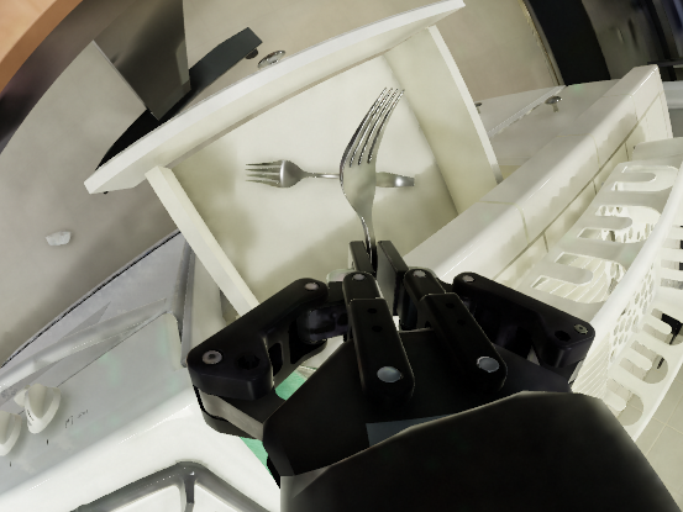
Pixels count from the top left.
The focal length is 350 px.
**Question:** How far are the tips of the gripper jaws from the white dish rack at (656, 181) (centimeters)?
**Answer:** 36.7

